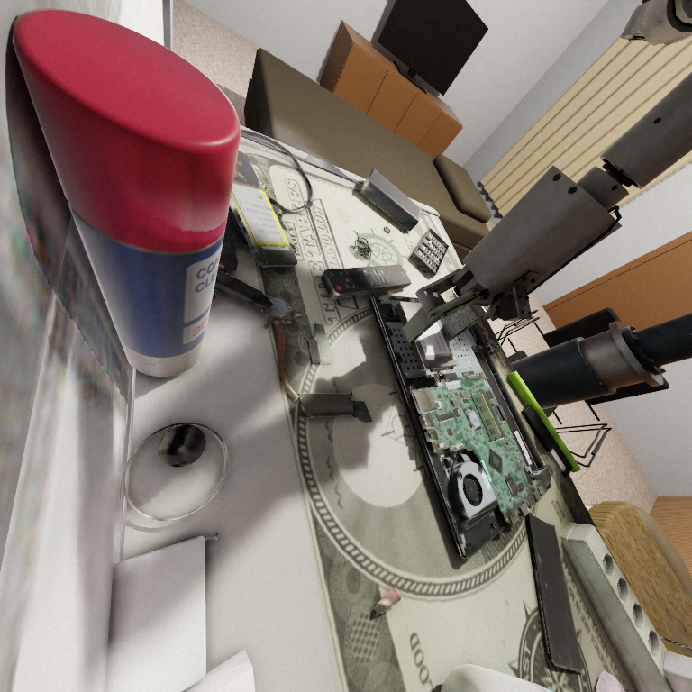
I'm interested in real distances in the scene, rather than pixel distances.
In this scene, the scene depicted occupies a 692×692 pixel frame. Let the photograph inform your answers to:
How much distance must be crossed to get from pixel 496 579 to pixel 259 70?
221.6 cm

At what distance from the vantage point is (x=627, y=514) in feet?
3.325

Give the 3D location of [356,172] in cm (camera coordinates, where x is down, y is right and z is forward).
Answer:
(-96.0, 5.7, 143.9)

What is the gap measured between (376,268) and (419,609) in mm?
417

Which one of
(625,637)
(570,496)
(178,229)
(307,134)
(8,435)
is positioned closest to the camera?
(8,435)

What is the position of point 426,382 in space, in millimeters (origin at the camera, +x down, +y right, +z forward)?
(51, 112, 360)

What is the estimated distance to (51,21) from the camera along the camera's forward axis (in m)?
0.073

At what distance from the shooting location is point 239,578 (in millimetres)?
195

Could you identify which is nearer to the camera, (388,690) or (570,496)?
(388,690)

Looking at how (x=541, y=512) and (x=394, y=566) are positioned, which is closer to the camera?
(x=394, y=566)

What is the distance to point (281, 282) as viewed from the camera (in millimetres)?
336

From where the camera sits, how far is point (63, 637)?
0.094 meters

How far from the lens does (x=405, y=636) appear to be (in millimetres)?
233

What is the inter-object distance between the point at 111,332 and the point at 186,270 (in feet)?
0.275

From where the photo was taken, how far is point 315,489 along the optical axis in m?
0.248

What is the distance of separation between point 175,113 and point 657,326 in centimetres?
87.4

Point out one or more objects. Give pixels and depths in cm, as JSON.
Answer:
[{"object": "spray can", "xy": [163, 214], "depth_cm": 9.5}, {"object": "flat white box", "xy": [156, 608], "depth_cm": 16.3}, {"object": "green memory stick", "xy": [495, 434], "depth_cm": 38.3}, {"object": "white power strip", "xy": [600, 563], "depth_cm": 36.2}, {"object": "open black laptop", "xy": [484, 468], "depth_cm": 34.5}, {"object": "hard drive", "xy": [434, 341], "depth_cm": 35.5}]

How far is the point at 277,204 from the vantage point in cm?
38.2
